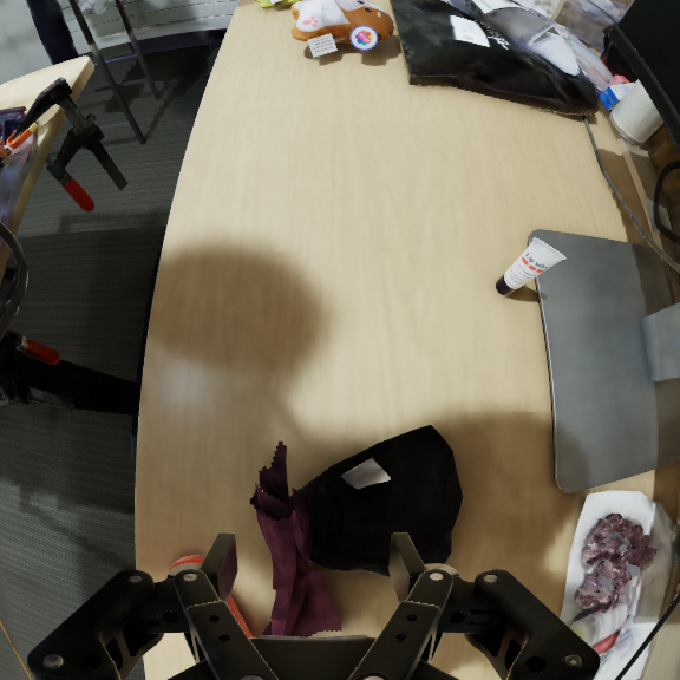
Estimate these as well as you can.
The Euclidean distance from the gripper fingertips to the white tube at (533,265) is 0.243 metres.
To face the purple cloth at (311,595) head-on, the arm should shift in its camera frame down.
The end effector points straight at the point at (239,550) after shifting 0.057 metres to the left and 0.063 metres down.
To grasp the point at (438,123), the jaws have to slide right.
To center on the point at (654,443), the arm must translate right.
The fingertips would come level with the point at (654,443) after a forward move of 0.109 metres.
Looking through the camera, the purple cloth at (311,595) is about 0.217 metres away.
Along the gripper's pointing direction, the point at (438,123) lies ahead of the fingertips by 0.183 metres.
